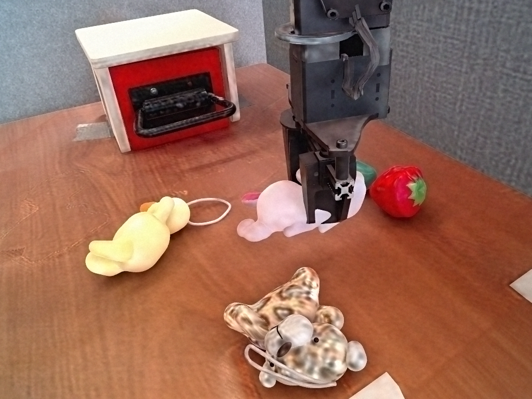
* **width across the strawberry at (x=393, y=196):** 4.0 centimeters
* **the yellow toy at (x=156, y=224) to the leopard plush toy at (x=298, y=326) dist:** 13.4 centimeters
